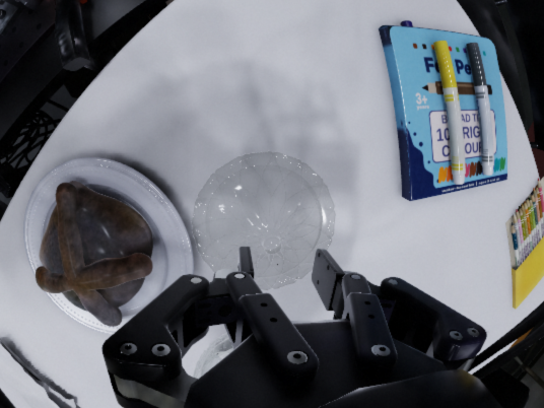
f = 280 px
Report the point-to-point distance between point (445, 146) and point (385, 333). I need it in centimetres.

22.9

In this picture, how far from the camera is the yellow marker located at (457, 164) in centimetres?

23.3

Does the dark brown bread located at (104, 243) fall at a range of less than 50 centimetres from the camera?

yep

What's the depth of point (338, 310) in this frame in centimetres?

13.0

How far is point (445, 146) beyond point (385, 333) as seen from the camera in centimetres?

16.0

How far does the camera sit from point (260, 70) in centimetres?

22.2

